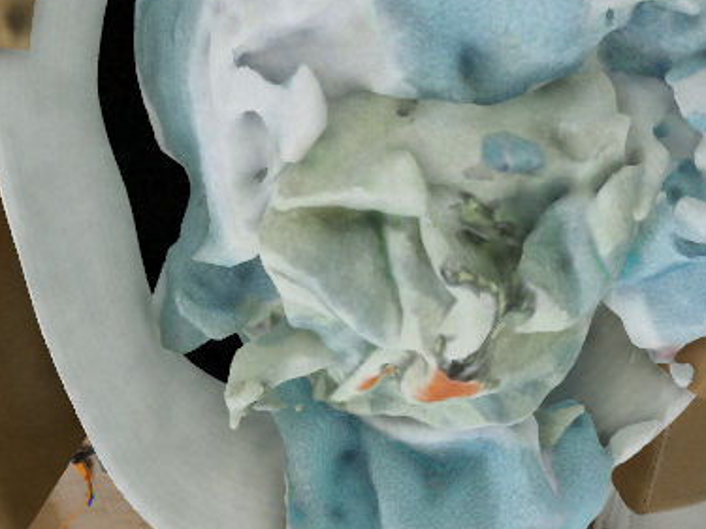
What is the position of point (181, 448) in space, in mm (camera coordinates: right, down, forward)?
(-99, 105, 311)

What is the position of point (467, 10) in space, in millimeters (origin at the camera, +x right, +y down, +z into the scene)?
(48, -108, 226)

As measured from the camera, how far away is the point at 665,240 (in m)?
0.22

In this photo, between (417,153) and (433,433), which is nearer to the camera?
(417,153)

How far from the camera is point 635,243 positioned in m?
0.24

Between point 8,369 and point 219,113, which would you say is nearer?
point 219,113

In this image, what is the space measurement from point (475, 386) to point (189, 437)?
186 millimetres

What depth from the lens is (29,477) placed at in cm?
46.8

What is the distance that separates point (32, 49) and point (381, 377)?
236 mm

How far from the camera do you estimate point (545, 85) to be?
0.859ft

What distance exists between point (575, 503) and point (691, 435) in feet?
0.69

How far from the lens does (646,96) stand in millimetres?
250

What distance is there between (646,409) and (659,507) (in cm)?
20.9

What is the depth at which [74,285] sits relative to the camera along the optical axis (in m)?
0.26

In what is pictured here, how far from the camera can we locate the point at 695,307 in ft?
0.80

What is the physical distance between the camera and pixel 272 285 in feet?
1.02

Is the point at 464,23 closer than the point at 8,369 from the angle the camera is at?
Yes
